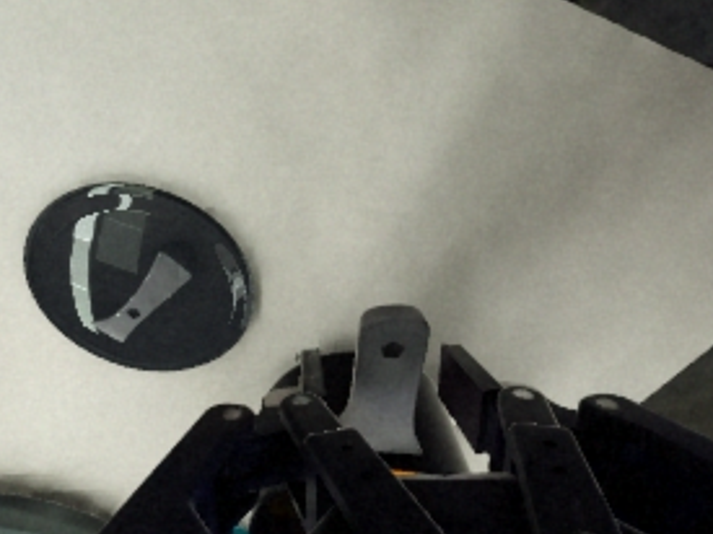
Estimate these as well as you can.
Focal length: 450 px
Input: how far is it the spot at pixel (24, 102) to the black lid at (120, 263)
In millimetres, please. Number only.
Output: 71
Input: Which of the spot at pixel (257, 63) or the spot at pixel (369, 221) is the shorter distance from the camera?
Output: spot at pixel (257, 63)
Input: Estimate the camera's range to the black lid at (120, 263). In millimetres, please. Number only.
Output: 190
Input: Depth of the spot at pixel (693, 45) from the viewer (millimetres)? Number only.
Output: 975
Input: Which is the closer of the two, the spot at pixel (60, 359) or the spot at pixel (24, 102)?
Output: spot at pixel (24, 102)
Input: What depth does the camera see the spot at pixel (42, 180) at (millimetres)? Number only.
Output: 177
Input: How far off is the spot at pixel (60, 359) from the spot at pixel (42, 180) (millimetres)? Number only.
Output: 109
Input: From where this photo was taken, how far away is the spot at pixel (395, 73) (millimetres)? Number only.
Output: 179
